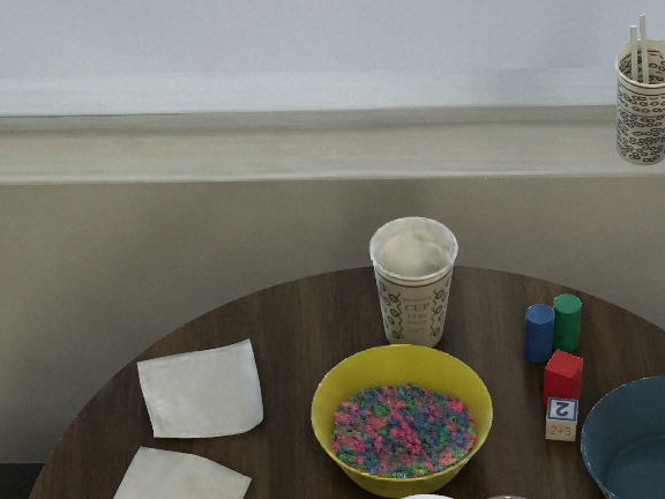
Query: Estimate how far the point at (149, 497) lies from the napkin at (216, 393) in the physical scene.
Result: Roughly 15 cm
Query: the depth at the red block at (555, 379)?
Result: Roughly 202 cm
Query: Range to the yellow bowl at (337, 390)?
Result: Roughly 202 cm
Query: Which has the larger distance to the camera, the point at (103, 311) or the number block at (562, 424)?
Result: The point at (103, 311)
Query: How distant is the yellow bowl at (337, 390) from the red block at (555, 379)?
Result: Roughly 22 cm
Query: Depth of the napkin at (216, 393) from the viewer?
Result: Roughly 209 cm
